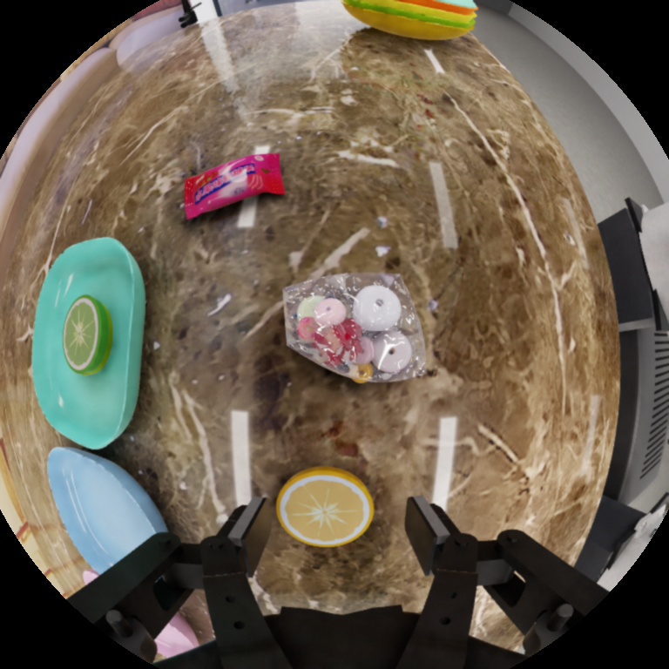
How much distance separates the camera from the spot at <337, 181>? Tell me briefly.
That's 0.137 meters.
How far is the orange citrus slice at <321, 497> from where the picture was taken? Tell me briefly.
It's about 0.111 meters away.
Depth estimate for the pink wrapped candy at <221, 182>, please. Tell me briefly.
The pink wrapped candy at <221, 182> sits about 0.123 meters away.
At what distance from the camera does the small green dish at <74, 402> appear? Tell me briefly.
It's roughly 0.120 meters from the lens.
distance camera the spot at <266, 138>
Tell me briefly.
Close to 0.141 meters.
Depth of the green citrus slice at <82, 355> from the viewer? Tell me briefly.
Its depth is about 0.106 meters.
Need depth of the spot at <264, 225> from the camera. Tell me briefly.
Roughly 0.134 meters from the viewpoint.
